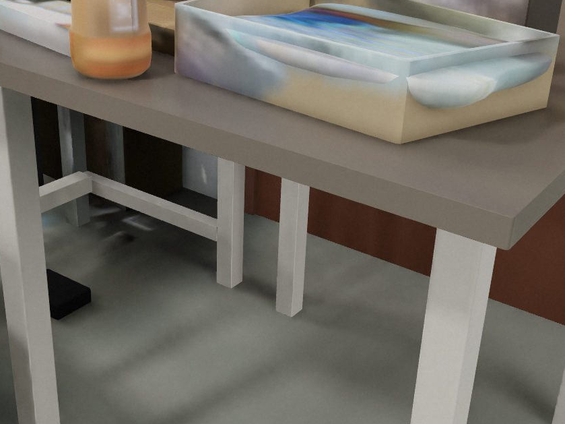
How far away from the viewer does the white box at [33, 18] sit (metres)?
0.75m

What is the depth value of the surface at [89, 215] (metres)?
2.02m

What's the as-the-crow-flies distance from the white box at [33, 18] to the orange drink bottle at [116, 21] (metres)?
0.14m

